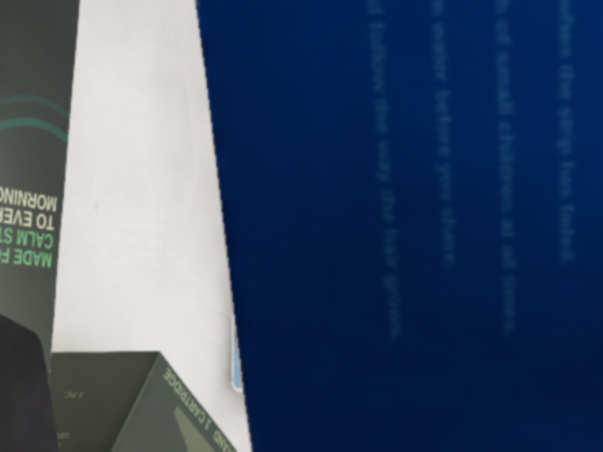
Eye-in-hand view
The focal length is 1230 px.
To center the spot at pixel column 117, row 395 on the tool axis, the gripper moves 4.8 inches to the left and 7.0 inches down.
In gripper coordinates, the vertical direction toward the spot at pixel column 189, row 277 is down.
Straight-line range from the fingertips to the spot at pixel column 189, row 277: 17.6 inches.
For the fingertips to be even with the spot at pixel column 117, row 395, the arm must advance 10.3 inches.
